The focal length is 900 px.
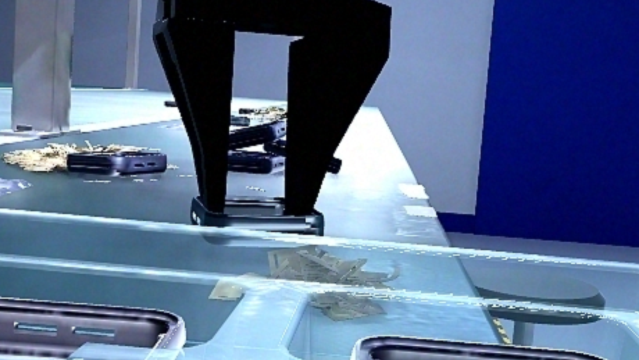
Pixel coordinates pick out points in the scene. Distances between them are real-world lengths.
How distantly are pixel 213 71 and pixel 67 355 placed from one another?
0.419 feet

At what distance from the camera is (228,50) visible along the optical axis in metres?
0.283

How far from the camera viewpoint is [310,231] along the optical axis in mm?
307

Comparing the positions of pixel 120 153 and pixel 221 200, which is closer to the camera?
pixel 221 200

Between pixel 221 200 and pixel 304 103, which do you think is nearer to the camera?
pixel 221 200

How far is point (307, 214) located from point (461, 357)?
154mm

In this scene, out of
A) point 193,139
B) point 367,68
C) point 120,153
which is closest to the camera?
point 367,68

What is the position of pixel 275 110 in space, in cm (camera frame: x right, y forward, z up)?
(-7.4, 152.5, 11.8)

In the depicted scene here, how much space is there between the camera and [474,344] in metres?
0.173

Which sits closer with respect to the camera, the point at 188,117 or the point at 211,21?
the point at 211,21

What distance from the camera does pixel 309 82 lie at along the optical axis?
13.59 inches

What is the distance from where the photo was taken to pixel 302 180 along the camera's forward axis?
0.317 metres

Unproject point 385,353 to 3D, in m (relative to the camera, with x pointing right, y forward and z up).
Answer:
(0.013, 0.172, -0.033)

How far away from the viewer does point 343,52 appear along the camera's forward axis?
0.967 ft

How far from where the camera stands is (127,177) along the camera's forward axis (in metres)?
0.505

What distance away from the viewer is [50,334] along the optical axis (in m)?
0.181

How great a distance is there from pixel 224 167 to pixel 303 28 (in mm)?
53

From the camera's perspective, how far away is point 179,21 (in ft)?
0.909

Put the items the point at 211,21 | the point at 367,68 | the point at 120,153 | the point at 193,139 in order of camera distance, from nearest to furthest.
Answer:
the point at 211,21
the point at 367,68
the point at 193,139
the point at 120,153

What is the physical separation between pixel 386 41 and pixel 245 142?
0.307m

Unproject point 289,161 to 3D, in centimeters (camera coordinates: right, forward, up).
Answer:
(-1.1, 33.8, 0.7)
